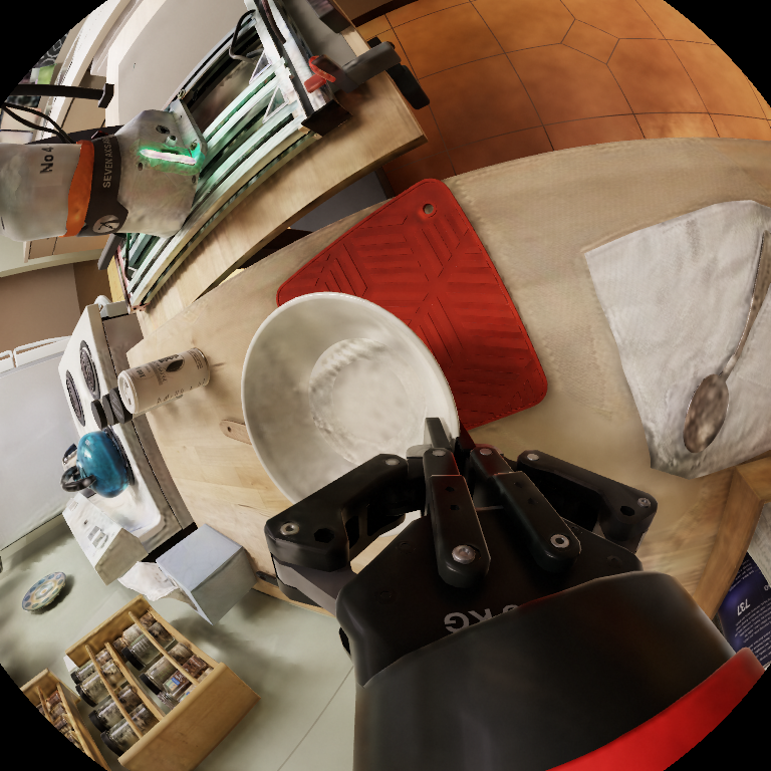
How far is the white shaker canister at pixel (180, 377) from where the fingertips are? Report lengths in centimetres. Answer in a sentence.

The white shaker canister lies roughly 31.9 cm from the fingertips.

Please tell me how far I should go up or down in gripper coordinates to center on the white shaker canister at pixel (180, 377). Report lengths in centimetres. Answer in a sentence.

The gripper's vertical error to the white shaker canister at pixel (180, 377), expressed in its own frame, is 1.5 cm down.

